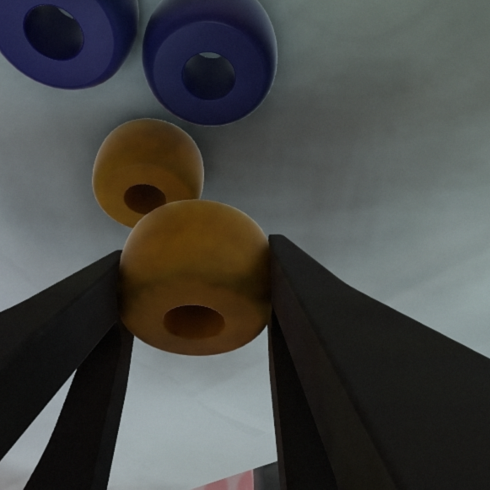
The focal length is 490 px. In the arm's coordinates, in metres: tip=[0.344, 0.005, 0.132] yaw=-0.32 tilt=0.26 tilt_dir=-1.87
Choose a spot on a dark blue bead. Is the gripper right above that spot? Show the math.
Dark blue bead: pixel (214, 17)
Spot straight below the gripper: (209, 128)
Gap right in the picture: about 0.003 m
Gap up in the picture: about 0.038 m
Picture right, in the arm's axes = (cos(yaw), sin(yaw)) = (cos(-0.32), sin(-0.32)) = (0.949, -0.315)
Picture up, in the arm's axes = (-sin(yaw), cos(yaw)) = (0.315, 0.949)
Move = gap right * picture right + gap up * picture up = 0.003 * (0.949, -0.315) + 0.038 * (0.315, 0.949) = (0.015, 0.035) m
Target = tip + move = (0.344, 0.005) + (0.015, 0.035) = (0.359, 0.040) m
Distance to move = sqrt(0.015^2 + 0.035^2) = 0.038 m
Lined up (within 0.02 m)? 0.038 >= 0.02, so no
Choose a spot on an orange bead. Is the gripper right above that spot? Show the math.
Orange bead: pixel (144, 147)
Spot straight below the gripper: (209, 128)
Gap right in the picture: about -0.015 m
Gap up in the picture: about 0.005 m (as if seen from straight overhead; perspective puts the point's pixel below the landing spot)
Picture right, in the arm's axes = (cos(yaw), sin(yaw)) = (cos(-0.32), sin(-0.32)) = (0.949, -0.315)
Picture up, in the arm's axes = (-sin(yaw), cos(yaw)) = (0.315, 0.949)
Move = gap right * picture right + gap up * picture up = -0.015 * (0.949, -0.315) + 0.005 * (0.315, 0.949) = (-0.013, 0.009) m
Target = tip + move = (0.344, 0.005) + (-0.013, 0.009) = (0.331, 0.014) m
Distance to move = sqrt((-0.013)^2 + 0.009^2) = 0.016 m
Lined up (within 0.02 m)? 0.016 < 0.02, so yes
